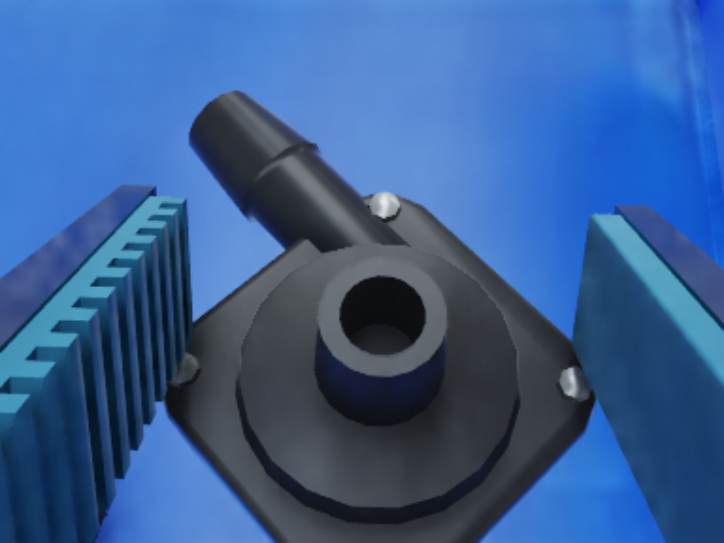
**What's the z-distance of the black pump @ <404, 445> from the camera?
a. 0.083 meters b. 0.177 meters**
a

**how far away is the spot at pixel <515, 374> from the camera in this shot
a. 0.087 meters b. 0.384 meters c. 0.182 meters d. 0.041 meters**
a

**Depth estimate for the spot at pixel <658, 131>, please.
a. 0.275 meters b. 0.161 meters**
a

